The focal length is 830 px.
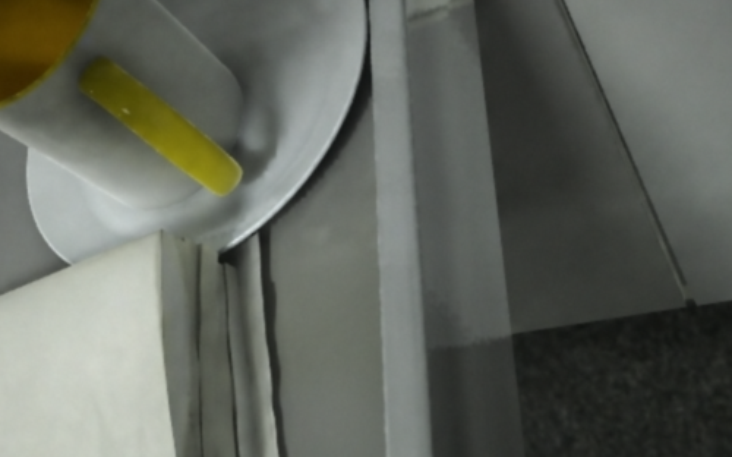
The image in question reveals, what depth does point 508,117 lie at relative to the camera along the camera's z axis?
1.667 feet

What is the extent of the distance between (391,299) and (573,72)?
288 millimetres

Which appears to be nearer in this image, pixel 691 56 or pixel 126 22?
pixel 126 22

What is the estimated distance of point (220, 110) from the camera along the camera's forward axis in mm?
352

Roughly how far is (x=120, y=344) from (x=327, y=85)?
14.1cm

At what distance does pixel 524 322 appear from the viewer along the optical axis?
0.849m

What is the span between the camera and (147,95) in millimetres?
281

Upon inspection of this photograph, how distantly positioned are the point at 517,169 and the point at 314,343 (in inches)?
11.67

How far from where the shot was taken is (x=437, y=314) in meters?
0.228

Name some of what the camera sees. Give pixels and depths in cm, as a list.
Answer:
- white mug [129,104]: 28.0 cm

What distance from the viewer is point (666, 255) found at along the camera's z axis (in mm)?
719

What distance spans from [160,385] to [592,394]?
77.5cm

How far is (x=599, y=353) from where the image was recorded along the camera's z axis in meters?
0.970

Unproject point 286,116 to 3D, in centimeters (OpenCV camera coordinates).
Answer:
(-3.5, -4.9, 35.7)

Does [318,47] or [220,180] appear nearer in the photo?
[220,180]

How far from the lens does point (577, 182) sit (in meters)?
0.584

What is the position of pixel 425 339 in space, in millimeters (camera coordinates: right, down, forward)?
(15, 29, 216)
